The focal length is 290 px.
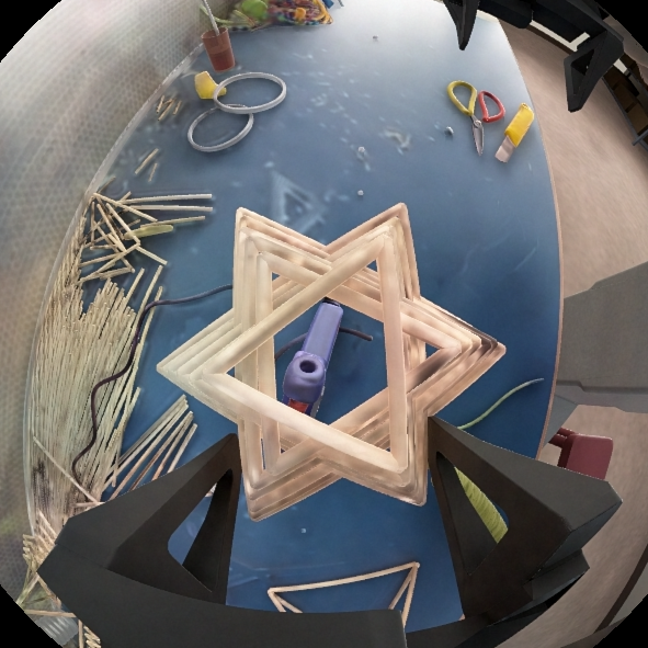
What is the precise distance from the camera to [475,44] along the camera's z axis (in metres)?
0.335

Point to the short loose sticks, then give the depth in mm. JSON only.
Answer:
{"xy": [122, 258], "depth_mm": 251}

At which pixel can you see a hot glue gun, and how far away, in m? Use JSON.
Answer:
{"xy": [310, 386], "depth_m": 0.143}

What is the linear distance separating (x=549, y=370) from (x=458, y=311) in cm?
13.0

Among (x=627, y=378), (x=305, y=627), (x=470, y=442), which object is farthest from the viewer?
(x=627, y=378)

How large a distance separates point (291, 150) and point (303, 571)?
0.434m

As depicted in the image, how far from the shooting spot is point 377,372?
239 mm

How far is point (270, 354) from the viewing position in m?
0.073

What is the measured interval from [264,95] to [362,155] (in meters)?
0.167

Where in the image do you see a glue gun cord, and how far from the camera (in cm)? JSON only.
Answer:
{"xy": [145, 310], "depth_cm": 23.5}

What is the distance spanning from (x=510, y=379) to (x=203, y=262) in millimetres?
317

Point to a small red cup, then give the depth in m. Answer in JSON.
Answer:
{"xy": [225, 63], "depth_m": 0.286}

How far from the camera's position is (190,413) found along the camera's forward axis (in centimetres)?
22.9

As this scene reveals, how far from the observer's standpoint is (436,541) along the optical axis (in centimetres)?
21.3

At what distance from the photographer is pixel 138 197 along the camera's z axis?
26.6cm

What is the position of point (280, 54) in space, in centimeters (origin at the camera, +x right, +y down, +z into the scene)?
(-7.1, -42.3, 30.9)

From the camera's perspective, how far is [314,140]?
27.6 centimetres

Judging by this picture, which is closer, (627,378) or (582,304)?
(627,378)

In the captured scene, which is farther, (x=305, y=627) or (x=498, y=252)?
(x=498, y=252)

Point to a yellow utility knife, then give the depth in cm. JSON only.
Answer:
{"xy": [503, 154], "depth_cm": 26.9}

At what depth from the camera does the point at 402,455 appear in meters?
0.066

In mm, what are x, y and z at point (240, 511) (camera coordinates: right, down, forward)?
(-77, 171, 218)
